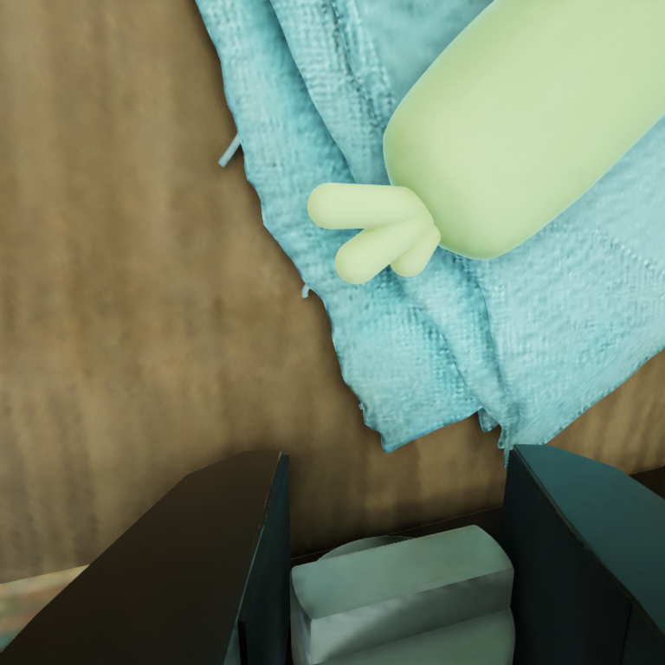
> What depth would a depth sensor at the camera report for the spot at pixel (81,51)?
The estimated depth of the spot at pixel (81,51) from the camera is 6.2 cm.
> Where along the depth axis is the spot at pixel (208,80), counting from the camera?
The spot at pixel (208,80) sits 6.7 cm from the camera.
> Which object has the greater depth, the spot at pixel (268,64) or the spot at pixel (319,471)?
Between the spot at pixel (268,64) and the spot at pixel (319,471), the object deeper in the scene is the spot at pixel (319,471).
> How far is the spot at pixel (83,477) from me, looking through this camera?
Relative to the camera, the spot at pixel (83,477) sits at a depth of 7.7 cm.
> Say the depth of the spot at pixel (504,400).
The spot at pixel (504,400) appears at a camera distance of 9.0 cm.
